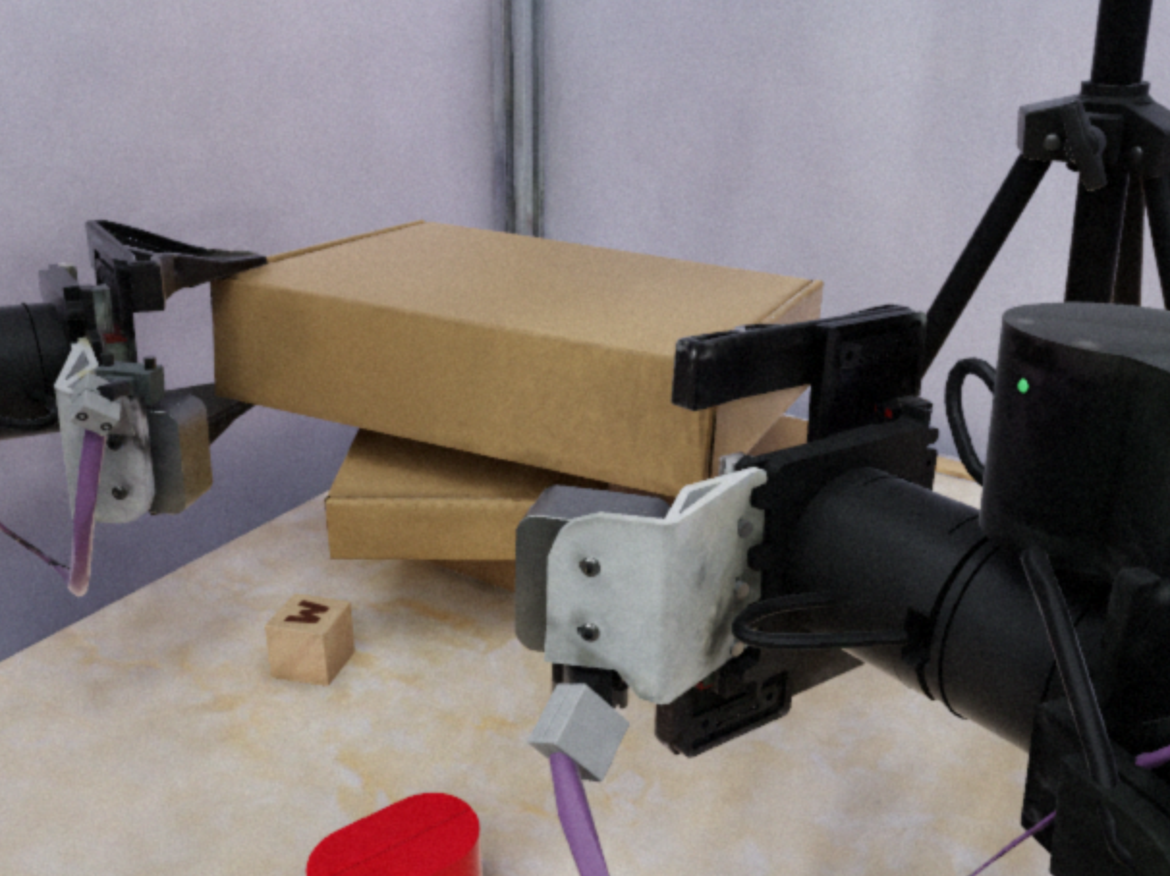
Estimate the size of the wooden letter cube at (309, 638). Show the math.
True span ≈ 4.5 cm
Edge pixels: (264, 632), (355, 646)
Span in the image = √((355 − 264)² + (646 − 632)²) = 92 px
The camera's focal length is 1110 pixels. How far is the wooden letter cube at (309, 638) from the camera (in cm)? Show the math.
Depth = focal length × true span / span in the image = 1110 × 4.5 / 92 = 54.3 cm
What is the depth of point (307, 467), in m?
0.791
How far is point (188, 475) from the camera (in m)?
0.423
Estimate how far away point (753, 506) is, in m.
0.332
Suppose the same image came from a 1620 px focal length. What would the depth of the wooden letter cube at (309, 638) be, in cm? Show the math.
Depth = focal length × true span / span in the image = 1620 × 4.5 / 92 = 79.2 cm
